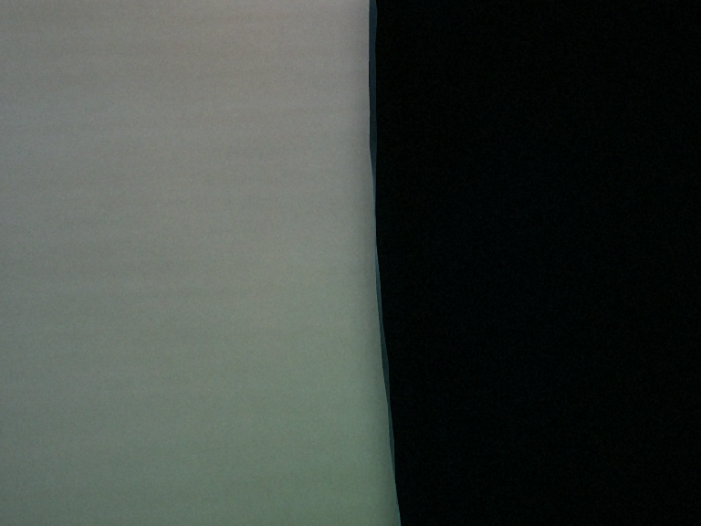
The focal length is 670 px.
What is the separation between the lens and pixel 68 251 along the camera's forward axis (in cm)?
13.0

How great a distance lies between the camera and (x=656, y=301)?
11.8 cm

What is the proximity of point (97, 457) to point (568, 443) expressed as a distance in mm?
78

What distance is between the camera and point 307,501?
0.360 feet

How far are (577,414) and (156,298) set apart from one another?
7.7 cm

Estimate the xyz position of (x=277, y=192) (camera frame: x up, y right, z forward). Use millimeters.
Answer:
(14, -15, 135)

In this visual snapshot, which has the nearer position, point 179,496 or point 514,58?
point 179,496

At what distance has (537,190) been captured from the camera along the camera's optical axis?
0.421 feet

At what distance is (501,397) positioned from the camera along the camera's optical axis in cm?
11.2

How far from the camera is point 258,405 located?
116 millimetres

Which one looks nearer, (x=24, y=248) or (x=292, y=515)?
(x=292, y=515)

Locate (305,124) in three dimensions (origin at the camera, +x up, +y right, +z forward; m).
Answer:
(0.029, -0.009, 0.141)

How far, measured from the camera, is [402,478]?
0.349 feet

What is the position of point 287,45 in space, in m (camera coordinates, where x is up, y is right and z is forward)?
(0.049, -0.014, 0.151)

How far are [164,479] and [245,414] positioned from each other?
0.055 feet

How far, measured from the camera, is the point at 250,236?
13.0cm

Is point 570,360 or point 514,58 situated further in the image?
point 514,58

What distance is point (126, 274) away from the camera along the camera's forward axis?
0.127 metres

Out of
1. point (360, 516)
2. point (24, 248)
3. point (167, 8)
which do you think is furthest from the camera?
point (167, 8)

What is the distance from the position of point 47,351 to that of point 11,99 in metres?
0.059

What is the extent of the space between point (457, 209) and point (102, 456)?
0.248ft

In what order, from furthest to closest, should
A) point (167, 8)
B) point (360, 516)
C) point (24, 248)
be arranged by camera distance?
point (167, 8) > point (24, 248) > point (360, 516)

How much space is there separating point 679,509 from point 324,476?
0.055 m
